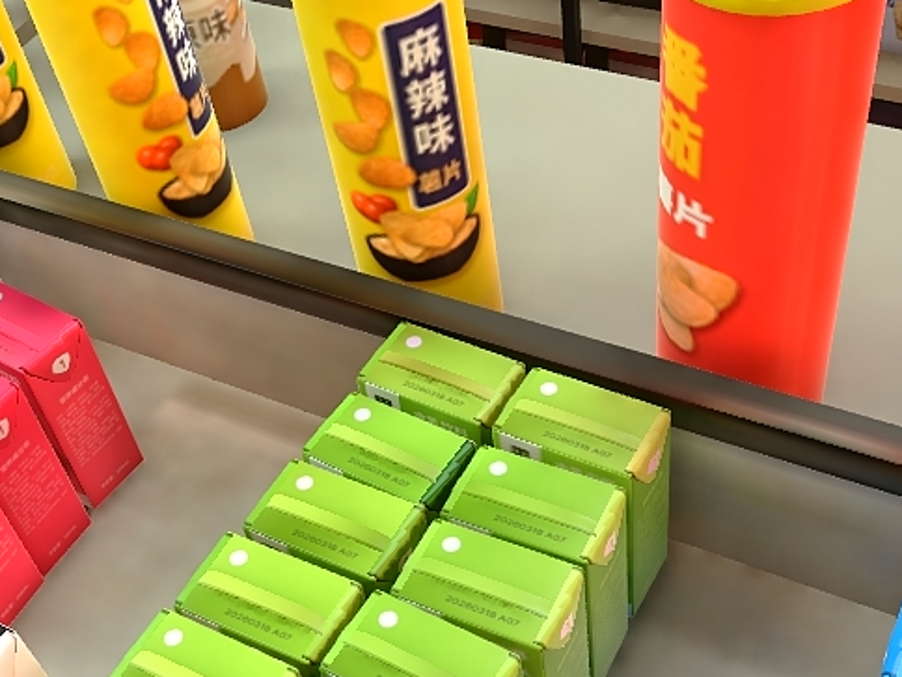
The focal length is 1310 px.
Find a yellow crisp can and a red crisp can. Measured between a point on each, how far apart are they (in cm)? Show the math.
Yellow crisp can: pixel (420, 144), depth ≈ 57.1 cm
Red crisp can: pixel (751, 252), depth ≈ 52.1 cm
Gap across the image ≈ 14.2 cm
Depth gap = 57.1 - 52.1 = 5.0 cm
Total distance = sqrt(gap across the image^2 + depth gap^2) = sqrt(14.2^2 + 5.0^2) = 15.1 cm
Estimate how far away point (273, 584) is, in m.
0.501
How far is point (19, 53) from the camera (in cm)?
74.0
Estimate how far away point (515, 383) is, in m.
0.557
